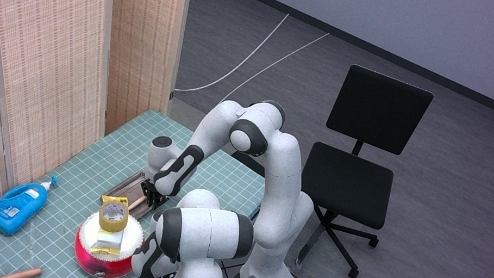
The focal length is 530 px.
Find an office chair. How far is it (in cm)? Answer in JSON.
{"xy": [379, 96], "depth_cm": 273.6}
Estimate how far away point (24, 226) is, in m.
1.902
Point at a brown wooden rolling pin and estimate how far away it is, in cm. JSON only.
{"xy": [38, 270], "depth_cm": 175.8}
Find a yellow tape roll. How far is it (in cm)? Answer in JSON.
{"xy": [119, 206], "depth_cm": 177.2}
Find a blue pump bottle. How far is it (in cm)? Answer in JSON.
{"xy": [7, 212], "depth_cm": 185.4}
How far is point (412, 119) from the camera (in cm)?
274.2
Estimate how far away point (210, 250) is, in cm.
113.2
